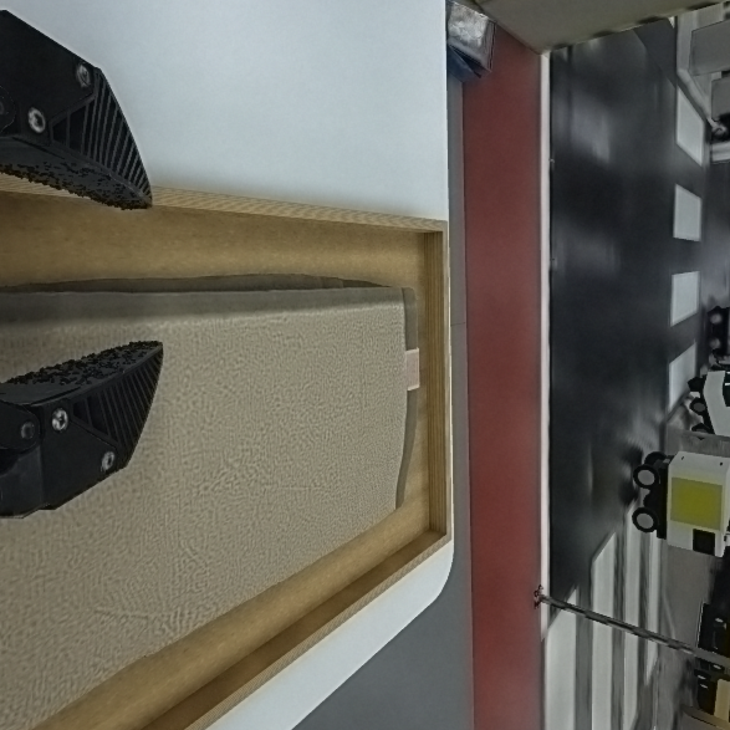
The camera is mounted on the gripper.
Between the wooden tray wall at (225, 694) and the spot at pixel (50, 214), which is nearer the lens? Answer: the spot at pixel (50, 214)
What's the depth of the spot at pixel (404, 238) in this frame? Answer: approximately 40.7 centimetres
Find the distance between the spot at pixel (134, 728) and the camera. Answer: approximately 26.6 centimetres
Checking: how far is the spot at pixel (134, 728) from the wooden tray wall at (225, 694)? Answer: approximately 4.4 centimetres
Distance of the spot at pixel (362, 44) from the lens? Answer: approximately 36.5 centimetres
